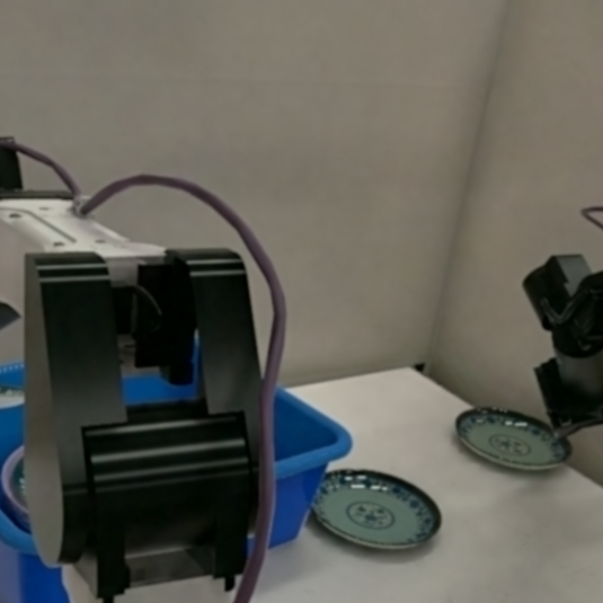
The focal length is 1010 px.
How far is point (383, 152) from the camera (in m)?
1.352
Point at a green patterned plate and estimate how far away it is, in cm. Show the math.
Location: (495, 442)
Endpoints: (454, 421), (571, 455)
Size in pixels = √((571 − 454)² + (455 − 421)²) = 122 px
Physical size ≈ 15.0 cm
Distance from the camera = focal length × physical size / size in pixels = 1010 × 15.0 / 122 = 124.2 cm
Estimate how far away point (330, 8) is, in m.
1.217
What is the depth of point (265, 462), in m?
0.378
